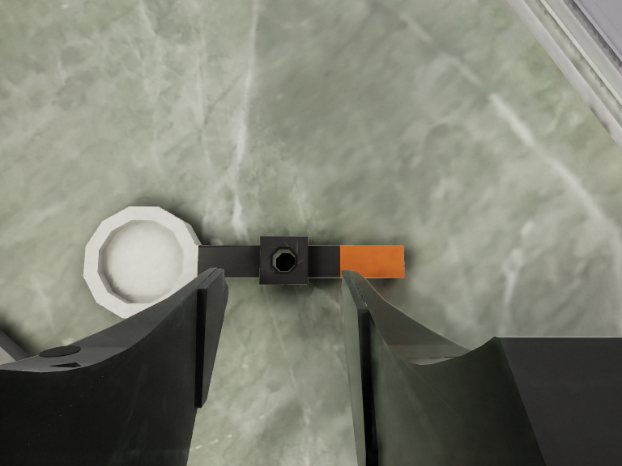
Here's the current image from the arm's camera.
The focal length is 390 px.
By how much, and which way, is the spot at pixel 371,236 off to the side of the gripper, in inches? That's 1.5 in right.
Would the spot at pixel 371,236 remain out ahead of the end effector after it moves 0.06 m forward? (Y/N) N
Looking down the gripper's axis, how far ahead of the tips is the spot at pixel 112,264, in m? 0.018 m in the pointing direction.
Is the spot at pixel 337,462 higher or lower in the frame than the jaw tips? In the frame, the spot at pixel 337,462 appears lower than the jaw tips.
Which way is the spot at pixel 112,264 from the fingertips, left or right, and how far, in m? It comes to 0.079 m left.
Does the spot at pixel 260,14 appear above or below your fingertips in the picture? The spot at pixel 260,14 appears above the fingertips in the picture.
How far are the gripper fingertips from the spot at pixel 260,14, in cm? 13.6 cm away.
